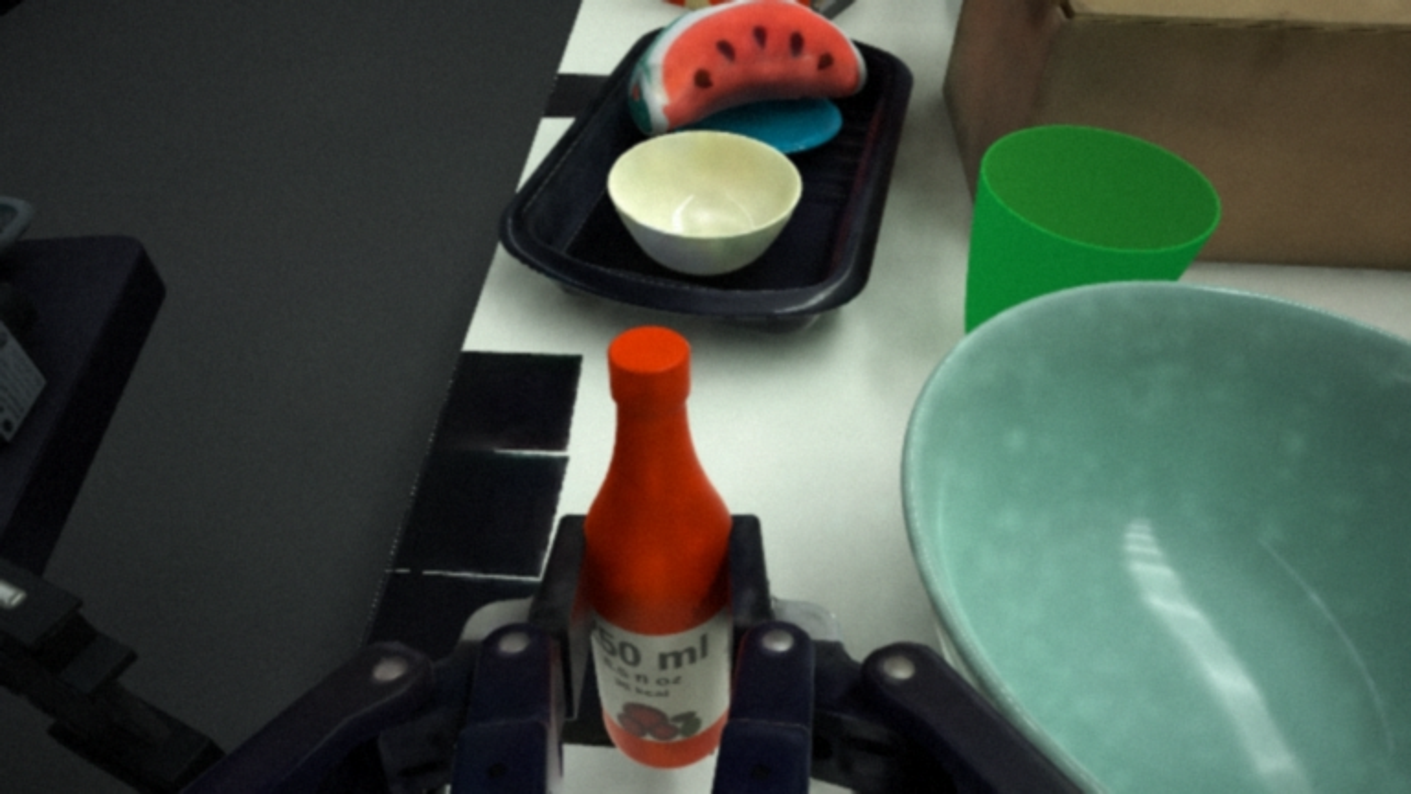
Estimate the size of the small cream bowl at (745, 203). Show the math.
True span ≈ 7.8 cm
Edge pixels: (613, 203), (796, 203)
Span in the image = 796 − 613 = 183 px
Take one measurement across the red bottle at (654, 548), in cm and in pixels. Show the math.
True span ≈ 2.7 cm
Edge pixels: (586, 548), (727, 548)
Span in the image = 727 − 586 = 141 px
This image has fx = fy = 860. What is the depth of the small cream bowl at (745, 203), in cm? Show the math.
Distance from the camera = focal length × true span / span in the image = 860 × 7.8 / 183 = 36.7 cm
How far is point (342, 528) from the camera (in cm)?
120.6
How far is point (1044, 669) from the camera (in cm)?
24.0
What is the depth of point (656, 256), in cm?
36.0
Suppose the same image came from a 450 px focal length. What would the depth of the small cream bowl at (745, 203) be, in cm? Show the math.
Distance from the camera = focal length × true span / span in the image = 450 × 7.8 / 183 = 19.2 cm
